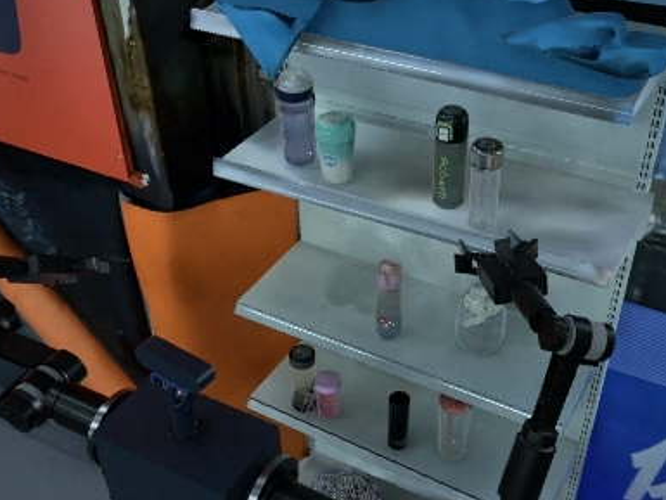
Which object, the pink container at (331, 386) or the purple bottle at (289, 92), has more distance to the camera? I'd go with the pink container.
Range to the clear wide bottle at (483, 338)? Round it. Roughly 2.0 m.
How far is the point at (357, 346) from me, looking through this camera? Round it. I'd say 2.1 m.
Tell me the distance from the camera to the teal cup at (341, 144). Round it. Roughly 1.8 m from the viewpoint.
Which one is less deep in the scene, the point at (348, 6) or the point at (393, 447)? Pretty sure it's the point at (348, 6).
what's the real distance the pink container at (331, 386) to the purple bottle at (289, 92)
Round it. roughly 0.9 m
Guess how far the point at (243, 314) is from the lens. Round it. About 2.2 m.
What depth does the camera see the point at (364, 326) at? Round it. Approximately 2.2 m.
